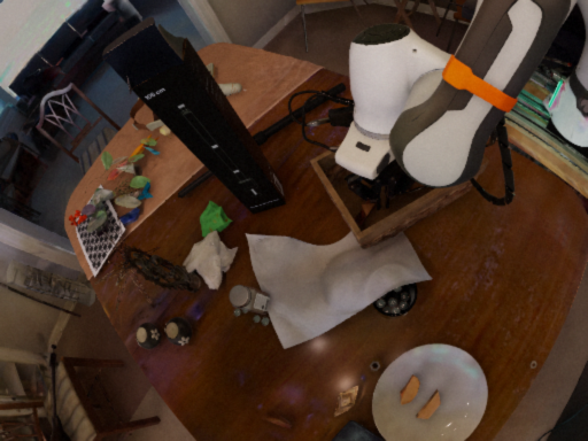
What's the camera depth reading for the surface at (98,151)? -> The surface at (98,151) sits about 1646 mm away.
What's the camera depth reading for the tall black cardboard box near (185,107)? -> The tall black cardboard box near (185,107) sits about 398 mm away.
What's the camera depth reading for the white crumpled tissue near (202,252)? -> The white crumpled tissue near (202,252) sits about 685 mm away.
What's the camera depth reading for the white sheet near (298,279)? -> The white sheet near (298,279) sits about 632 mm away.
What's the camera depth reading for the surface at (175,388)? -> The surface at (175,388) sits about 611 mm away.
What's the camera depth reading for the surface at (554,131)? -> The surface at (554,131) sits about 499 mm away.
